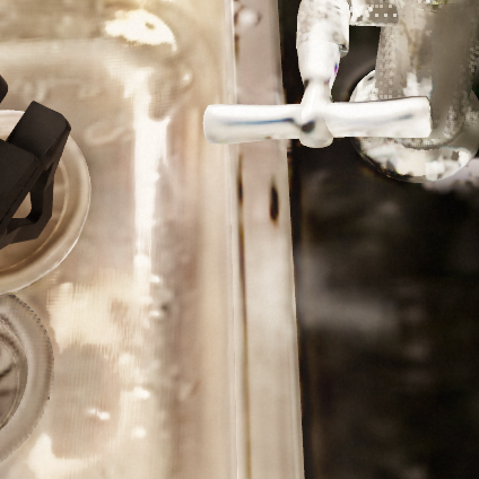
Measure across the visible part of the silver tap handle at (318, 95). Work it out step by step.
Real size ≈ 2.8 cm
Opposite edges: (318, 39), (318, 147)
Apparent size = 147 − 39 = 108 px
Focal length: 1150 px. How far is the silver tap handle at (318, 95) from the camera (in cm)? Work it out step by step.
Depth = focal length × real size ÷ apparent size = 1150 × 2.8 ÷ 108 = 29.8 cm
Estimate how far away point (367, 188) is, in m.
0.356
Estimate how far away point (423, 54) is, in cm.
31.1
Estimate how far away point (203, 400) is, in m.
0.512
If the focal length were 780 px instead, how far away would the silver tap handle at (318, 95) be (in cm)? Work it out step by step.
Depth = focal length × real size ÷ apparent size = 780 × 2.8 ÷ 108 = 20.2 cm
